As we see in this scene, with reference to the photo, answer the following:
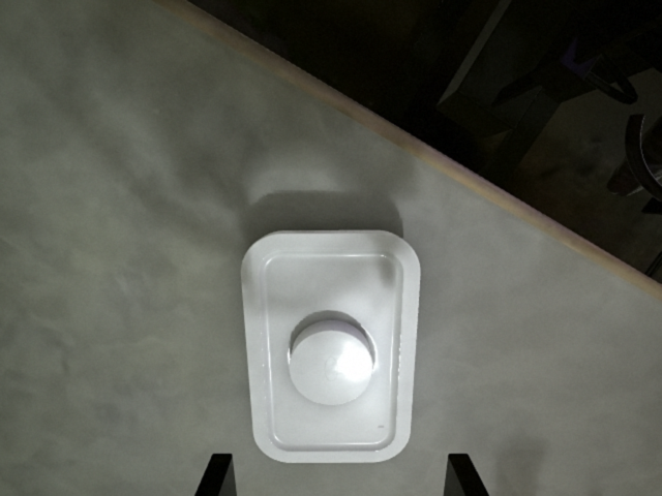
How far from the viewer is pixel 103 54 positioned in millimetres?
164

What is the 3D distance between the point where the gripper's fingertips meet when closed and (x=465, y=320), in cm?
13.9

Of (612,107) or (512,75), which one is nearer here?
(512,75)

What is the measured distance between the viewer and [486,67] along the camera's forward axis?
2.036 feet

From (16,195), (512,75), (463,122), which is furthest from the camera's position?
(463,122)

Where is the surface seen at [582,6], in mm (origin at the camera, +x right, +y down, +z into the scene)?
(173, -166, 186)

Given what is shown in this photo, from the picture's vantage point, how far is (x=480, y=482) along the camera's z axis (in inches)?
3.25

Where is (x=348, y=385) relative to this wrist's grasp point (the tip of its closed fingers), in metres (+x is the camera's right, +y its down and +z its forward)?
(0.006, 0.005, 0.060)

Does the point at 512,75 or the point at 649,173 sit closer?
the point at 649,173

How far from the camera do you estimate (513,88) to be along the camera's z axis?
272 millimetres

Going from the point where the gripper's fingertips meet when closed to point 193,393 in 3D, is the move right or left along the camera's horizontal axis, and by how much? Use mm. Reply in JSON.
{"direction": "left", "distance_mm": 111}

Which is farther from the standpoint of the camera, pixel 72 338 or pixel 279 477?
pixel 279 477

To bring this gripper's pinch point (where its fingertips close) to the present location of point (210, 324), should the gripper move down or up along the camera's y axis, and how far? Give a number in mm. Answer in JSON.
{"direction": "up", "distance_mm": 20}

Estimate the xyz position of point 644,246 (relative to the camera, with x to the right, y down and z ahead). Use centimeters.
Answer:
(111.0, -0.5, 96.0)

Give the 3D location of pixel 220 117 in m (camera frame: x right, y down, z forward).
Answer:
(-0.070, -0.083, 0.172)

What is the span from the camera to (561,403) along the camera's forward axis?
21.5cm

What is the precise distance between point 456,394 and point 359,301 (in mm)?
126

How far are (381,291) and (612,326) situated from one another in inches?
7.32

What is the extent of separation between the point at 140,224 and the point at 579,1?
33.6 centimetres

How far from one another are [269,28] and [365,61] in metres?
0.307

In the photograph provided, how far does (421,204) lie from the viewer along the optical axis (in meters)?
0.183

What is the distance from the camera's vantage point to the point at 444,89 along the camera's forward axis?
856 millimetres

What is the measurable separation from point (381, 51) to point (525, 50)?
394mm

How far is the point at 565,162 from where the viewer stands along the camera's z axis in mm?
901

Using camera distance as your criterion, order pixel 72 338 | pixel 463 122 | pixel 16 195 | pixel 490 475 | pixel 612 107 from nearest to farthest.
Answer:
pixel 16 195, pixel 72 338, pixel 490 475, pixel 463 122, pixel 612 107

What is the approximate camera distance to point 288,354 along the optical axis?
171 millimetres

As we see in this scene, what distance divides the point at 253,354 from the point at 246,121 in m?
0.147
